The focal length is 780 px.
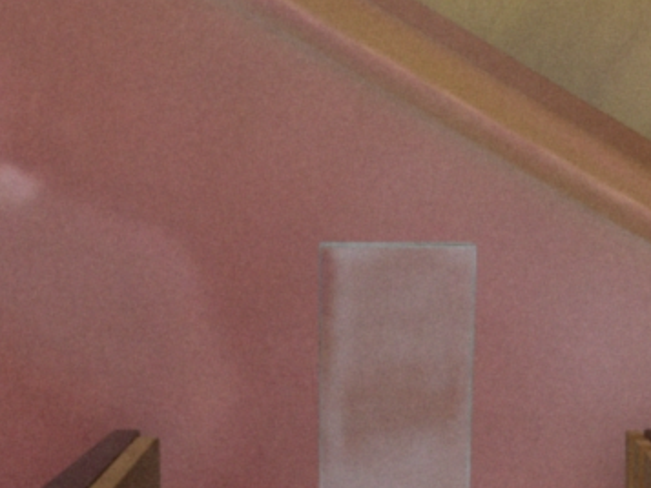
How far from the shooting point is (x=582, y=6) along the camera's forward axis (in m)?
0.614

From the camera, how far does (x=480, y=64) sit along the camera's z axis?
0.218 meters

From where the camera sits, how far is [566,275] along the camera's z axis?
13.1cm

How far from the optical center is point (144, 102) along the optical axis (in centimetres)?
13.1

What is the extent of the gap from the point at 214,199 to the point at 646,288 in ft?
0.248

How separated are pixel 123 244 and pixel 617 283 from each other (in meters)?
0.085

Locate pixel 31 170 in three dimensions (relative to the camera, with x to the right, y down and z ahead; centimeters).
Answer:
(-4.9, -1.3, 13.5)

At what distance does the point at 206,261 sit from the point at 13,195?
0.034 metres

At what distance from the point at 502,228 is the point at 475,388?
0.029 m

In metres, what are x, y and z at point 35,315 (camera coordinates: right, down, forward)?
(-0.050, 0.012, 0.140)

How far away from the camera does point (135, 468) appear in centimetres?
10.7

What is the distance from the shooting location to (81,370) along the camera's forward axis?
0.464 ft

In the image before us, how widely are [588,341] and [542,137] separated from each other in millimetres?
41

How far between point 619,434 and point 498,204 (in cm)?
4.7

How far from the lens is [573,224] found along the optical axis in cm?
12.9

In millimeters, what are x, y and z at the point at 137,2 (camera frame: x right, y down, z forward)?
(-30, -39, 128)

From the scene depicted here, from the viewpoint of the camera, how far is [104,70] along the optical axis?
131 millimetres

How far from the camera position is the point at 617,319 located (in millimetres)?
132
